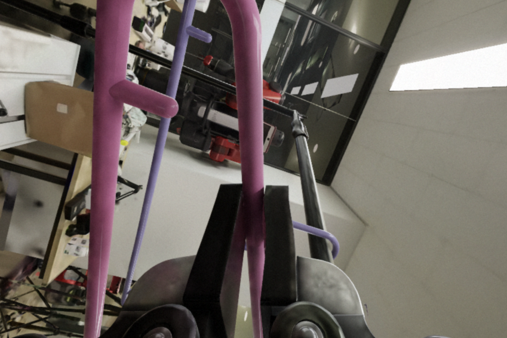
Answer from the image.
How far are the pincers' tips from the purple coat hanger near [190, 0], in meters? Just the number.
0.137
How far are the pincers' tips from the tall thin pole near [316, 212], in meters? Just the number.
0.222
